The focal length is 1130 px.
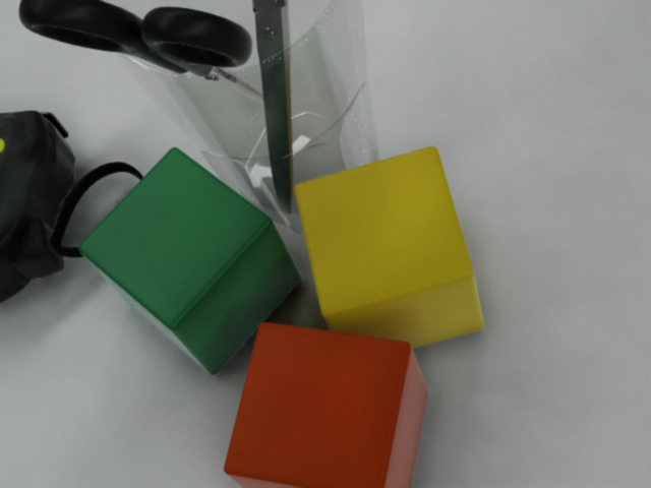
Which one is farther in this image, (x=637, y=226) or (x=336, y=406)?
(x=637, y=226)

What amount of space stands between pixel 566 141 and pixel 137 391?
0.598 ft

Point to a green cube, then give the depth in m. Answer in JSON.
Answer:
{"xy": [178, 280], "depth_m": 0.367}

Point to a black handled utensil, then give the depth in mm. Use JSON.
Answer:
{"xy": [198, 52], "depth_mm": 314}

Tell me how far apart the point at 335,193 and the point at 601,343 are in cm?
10.5

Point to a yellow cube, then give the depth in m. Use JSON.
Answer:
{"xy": [410, 242], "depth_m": 0.357}

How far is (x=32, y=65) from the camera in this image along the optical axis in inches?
18.98

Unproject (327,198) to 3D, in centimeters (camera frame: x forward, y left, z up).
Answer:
(37.0, -0.1, 1.5)

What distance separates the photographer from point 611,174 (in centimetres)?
40.9

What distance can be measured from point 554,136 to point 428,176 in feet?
0.252

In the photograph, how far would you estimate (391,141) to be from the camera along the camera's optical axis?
1.418 feet

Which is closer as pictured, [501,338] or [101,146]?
[501,338]

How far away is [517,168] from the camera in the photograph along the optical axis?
41.7cm

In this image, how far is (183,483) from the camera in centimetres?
39.1

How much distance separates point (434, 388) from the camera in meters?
0.388

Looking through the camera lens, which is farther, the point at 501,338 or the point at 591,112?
the point at 591,112

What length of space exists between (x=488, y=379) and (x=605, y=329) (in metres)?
0.043

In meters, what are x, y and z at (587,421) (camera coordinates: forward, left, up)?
(0.373, -0.087, -0.059)

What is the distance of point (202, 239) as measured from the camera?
372 mm

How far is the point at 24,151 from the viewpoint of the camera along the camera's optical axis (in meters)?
0.423
